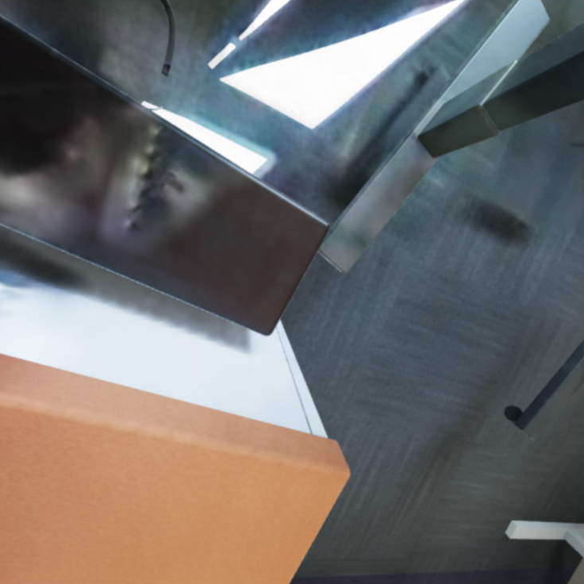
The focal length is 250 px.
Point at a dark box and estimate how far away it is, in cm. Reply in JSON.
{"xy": [105, 180], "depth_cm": 23.7}
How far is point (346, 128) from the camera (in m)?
0.675
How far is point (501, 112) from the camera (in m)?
0.327
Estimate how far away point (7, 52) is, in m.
0.204
